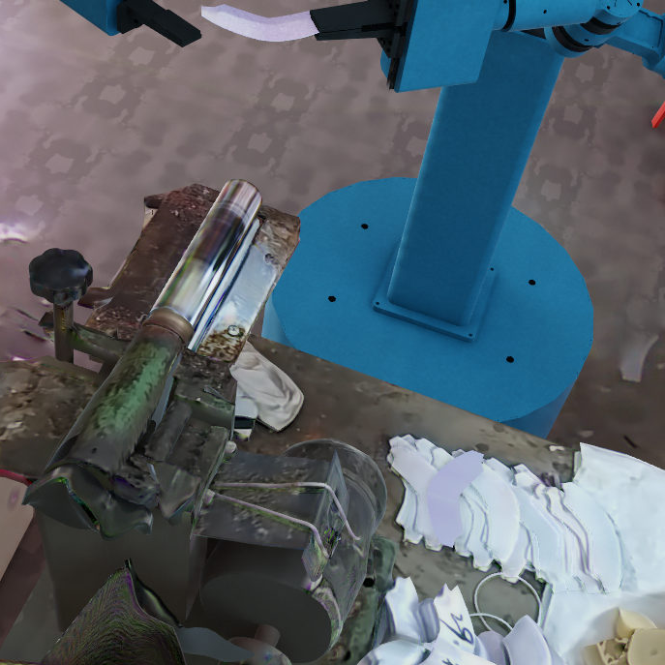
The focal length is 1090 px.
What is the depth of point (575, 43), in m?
1.098
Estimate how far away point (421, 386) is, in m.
1.706
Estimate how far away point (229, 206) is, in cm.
92.2
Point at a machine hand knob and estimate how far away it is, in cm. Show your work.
Location: (50, 274)
Opposite edges: (30, 276), (92, 276)
Size in the image = 92 - 30 = 62 px
Real size ≈ 4.3 cm
Depth = focal length * real size / size in the image = 1090 * 4.3 / 62 = 75.6 cm
